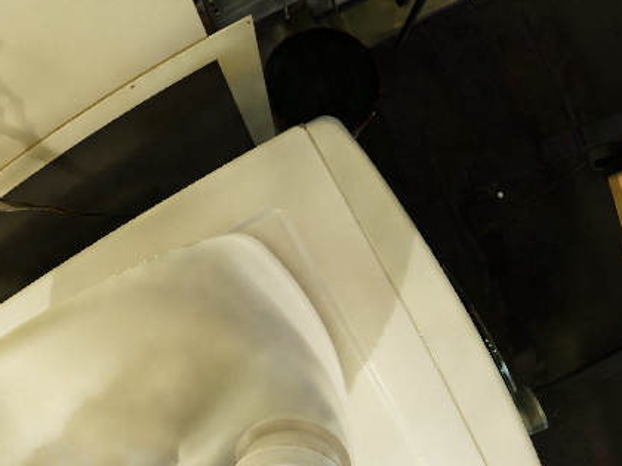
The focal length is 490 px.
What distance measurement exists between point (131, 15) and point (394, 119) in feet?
3.825

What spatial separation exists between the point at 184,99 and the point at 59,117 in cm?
15.4

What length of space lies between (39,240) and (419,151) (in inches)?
41.69

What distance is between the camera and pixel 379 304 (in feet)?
1.183

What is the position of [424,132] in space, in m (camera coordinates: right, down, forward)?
(0.332, -0.294, 1.391)

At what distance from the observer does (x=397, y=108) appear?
138.9 centimetres

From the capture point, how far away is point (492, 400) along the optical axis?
1.192 feet

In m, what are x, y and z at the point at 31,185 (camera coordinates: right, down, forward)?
(-0.294, -0.051, 0.458)

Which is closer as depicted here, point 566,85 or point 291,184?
point 291,184

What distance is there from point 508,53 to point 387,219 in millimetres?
1313

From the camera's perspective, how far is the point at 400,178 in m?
1.387

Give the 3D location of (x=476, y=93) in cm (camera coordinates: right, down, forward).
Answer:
(50.4, -42.3, 139.8)

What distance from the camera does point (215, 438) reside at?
13.5cm

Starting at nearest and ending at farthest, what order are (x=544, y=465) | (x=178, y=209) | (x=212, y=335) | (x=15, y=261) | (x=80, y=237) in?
(x=212, y=335) < (x=178, y=209) < (x=15, y=261) < (x=80, y=237) < (x=544, y=465)

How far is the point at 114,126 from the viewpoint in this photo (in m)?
0.454

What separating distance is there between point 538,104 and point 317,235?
4.365 feet

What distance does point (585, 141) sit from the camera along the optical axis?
129.2cm

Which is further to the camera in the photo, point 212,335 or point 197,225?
point 197,225

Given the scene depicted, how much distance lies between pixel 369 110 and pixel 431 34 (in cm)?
69.6

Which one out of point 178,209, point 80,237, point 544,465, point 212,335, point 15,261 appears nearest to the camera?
point 212,335

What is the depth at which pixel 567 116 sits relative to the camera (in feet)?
4.618

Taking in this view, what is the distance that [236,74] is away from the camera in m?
0.504
